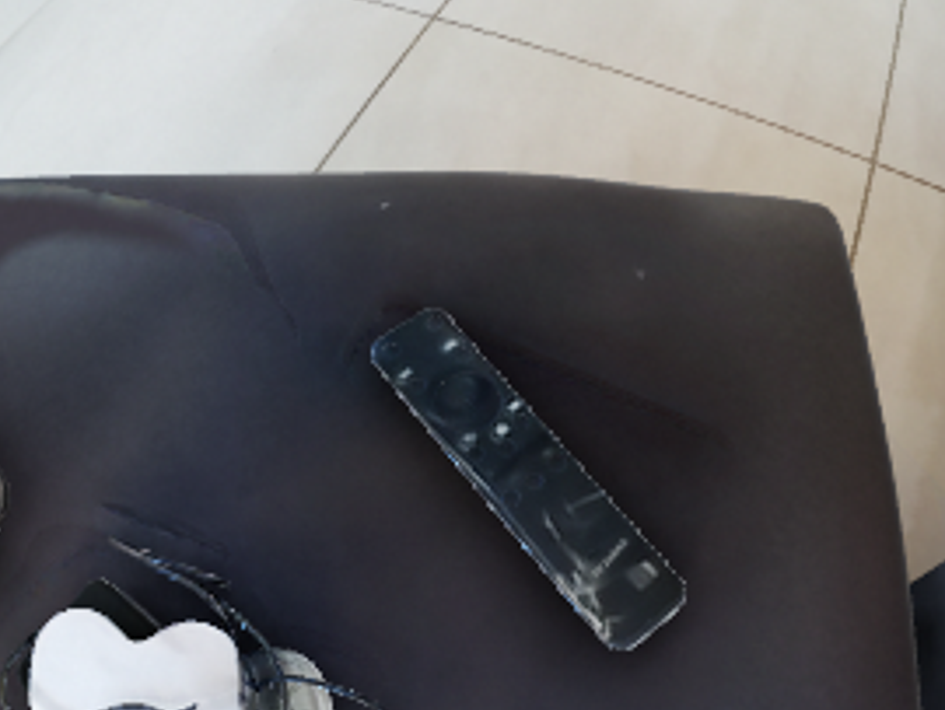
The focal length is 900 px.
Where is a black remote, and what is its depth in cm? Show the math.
Location: (530, 456)
Edge pixels: (492, 506), (563, 444)
Size in pixels = √((563 - 492)² + (506 - 444)²) = 94 px
True size ≈ 3.4 cm
Depth = focal length × true size / size in pixels = 900 × 3.4 / 94 = 32.6 cm
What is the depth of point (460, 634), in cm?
30.4
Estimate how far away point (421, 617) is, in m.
0.307
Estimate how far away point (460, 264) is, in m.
0.387
